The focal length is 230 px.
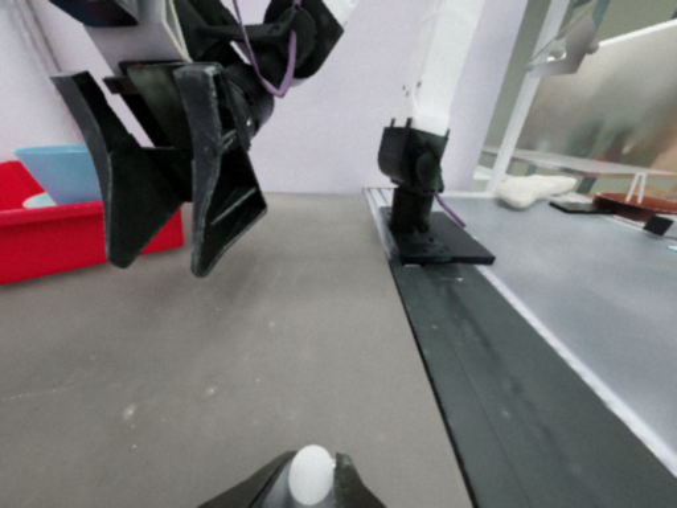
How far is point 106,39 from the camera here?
0.140 meters

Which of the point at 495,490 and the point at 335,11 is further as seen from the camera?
the point at 335,11

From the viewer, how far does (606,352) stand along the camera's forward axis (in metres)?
0.197

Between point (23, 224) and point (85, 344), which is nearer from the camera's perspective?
point (85, 344)

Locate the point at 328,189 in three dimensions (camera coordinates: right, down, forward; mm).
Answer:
(-29, -187, 663)

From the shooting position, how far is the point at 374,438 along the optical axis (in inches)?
5.59

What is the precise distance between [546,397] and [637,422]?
52mm

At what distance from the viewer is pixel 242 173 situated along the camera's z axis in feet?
0.571

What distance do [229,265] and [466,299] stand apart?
0.965 feet

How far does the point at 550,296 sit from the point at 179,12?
0.445 m

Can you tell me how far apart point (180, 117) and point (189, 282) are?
0.613 ft

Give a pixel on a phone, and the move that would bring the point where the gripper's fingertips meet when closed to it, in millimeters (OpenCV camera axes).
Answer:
[561,207], offset (521, -181, 435)

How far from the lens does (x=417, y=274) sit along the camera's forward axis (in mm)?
292

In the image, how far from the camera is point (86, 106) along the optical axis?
142 mm

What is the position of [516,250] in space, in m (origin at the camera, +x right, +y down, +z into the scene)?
(0.276, -0.005, 0.354)

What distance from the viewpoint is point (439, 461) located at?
133 millimetres

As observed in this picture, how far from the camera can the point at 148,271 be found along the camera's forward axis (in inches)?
11.34
